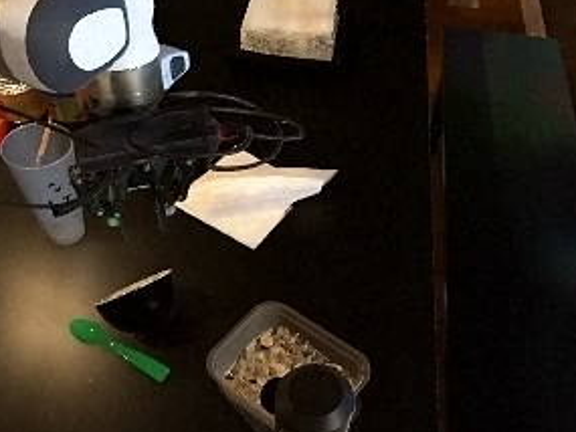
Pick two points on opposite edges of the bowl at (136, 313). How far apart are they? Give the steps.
True span ≈ 9.9 cm
Edge pixels: (108, 324), (177, 290)
Apparent span = sqrt((177 - 108)^2 + (324 - 290)^2) = 77 px
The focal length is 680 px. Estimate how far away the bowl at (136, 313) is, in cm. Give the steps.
Depth = focal length * true span / apparent span = 680 * 9.9 / 77 = 87.4 cm
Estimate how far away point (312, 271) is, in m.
1.040
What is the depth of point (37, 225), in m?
1.062
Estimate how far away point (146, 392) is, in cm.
89.7
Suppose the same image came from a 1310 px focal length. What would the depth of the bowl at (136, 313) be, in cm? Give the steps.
Depth = focal length * true span / apparent span = 1310 * 9.9 / 77 = 168.4 cm
